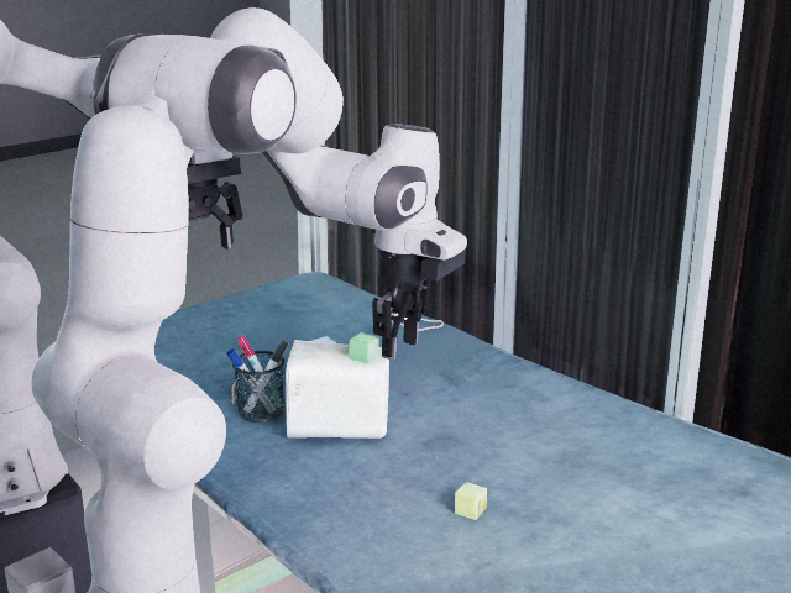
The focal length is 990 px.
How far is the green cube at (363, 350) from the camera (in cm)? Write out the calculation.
True span ≈ 4.9 cm
Endpoints: (362, 363), (365, 333)
Span in the image = sqrt((365 - 362)^2 + (363 - 333)^2) = 30 px
Depth = focal length * true span / span in the image = 990 * 4.9 / 30 = 161.7 cm
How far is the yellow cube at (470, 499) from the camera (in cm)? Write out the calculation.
True span ≈ 4.5 cm
Endpoints: (465, 516), (475, 485)
Span in the image = sqrt((475 - 465)^2 + (516 - 485)^2) = 33 px
Depth = focal length * true span / span in the image = 990 * 4.5 / 33 = 135.0 cm
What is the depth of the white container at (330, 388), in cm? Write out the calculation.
True span ≈ 16.1 cm
Endpoints: (286, 388), (387, 388)
Span in the image = 387 - 286 = 101 px
Depth = focal length * true span / span in the image = 990 * 16.1 / 101 = 157.8 cm
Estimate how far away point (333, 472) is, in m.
1.52
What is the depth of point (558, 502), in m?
1.44
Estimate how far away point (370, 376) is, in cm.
156.9
